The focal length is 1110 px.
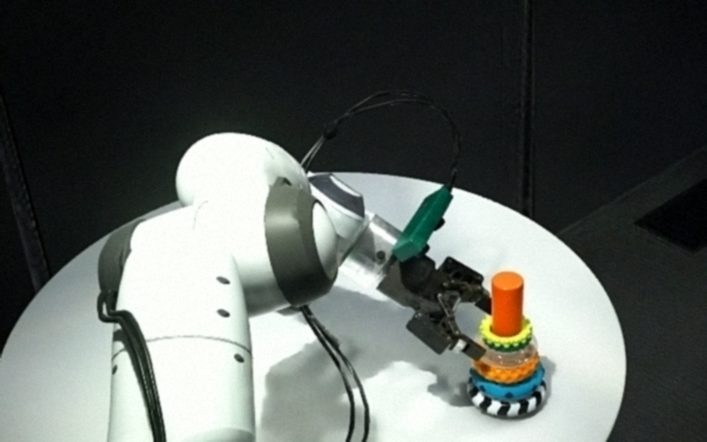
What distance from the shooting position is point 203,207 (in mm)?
980

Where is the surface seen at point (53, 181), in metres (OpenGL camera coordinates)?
(-0.628, 0.082, -2.318)

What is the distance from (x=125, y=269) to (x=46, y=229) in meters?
1.54

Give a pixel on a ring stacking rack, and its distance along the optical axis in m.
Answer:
(503, 282), 1.406 m

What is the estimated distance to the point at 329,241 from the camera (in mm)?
961

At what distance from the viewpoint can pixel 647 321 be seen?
326.2 centimetres

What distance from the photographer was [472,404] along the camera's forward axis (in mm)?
1501

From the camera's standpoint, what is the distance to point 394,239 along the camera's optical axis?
4.718 feet

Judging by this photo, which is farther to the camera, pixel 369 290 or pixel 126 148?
pixel 126 148

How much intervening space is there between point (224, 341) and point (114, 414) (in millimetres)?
97

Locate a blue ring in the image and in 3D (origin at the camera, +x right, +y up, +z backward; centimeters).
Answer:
(504,392), at (19.8, -22.5, -145.3)

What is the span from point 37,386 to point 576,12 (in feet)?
7.02

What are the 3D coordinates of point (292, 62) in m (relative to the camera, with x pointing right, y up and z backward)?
(-0.144, 0.373, -2.610)

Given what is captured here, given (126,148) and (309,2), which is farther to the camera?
(309,2)

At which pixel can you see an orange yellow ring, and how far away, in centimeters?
(524, 374), 144.5 centimeters

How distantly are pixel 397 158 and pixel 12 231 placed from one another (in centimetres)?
109.1

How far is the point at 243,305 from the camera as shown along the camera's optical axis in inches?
34.65

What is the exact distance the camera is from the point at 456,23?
9.597 feet

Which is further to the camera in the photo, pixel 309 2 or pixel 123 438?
pixel 309 2

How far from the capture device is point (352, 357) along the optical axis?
5.228 feet
